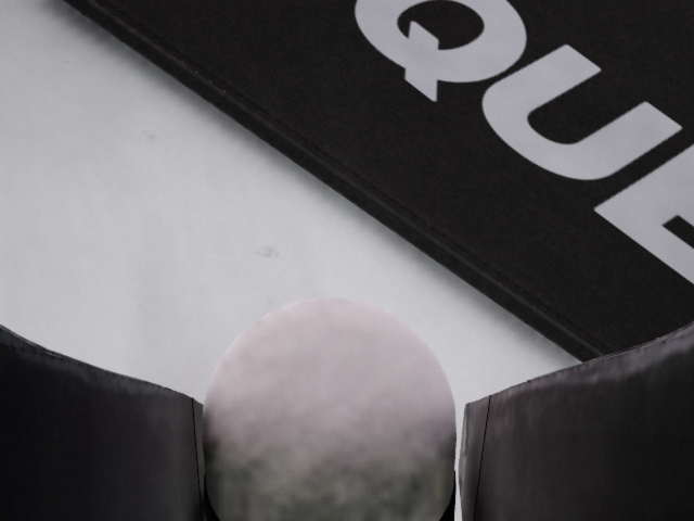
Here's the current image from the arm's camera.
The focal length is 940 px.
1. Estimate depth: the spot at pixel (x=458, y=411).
About 22.9 centimetres.
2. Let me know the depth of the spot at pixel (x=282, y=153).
About 25.1 centimetres.
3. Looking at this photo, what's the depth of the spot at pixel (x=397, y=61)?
About 27.2 centimetres.
